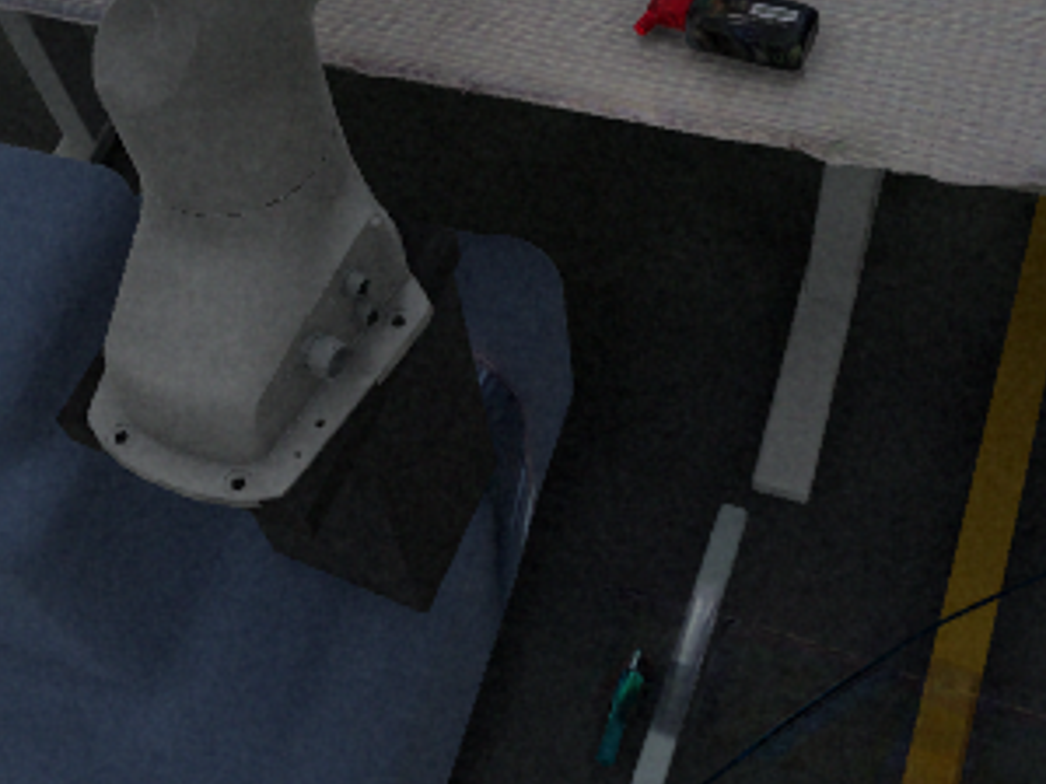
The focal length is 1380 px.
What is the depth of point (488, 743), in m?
1.393
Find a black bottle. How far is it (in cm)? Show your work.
Position in the image: (788, 36)
Opposite edges: (689, 13), (814, 41)
Span in pixels = √((814 − 689)² + (41 − 13)²) = 128 px
True span ≈ 8.1 cm
Depth = focal length × true span / span in pixels = 1380 × 8.1 / 128 = 87.3 cm
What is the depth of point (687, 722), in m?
1.372
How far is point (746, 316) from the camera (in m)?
1.612
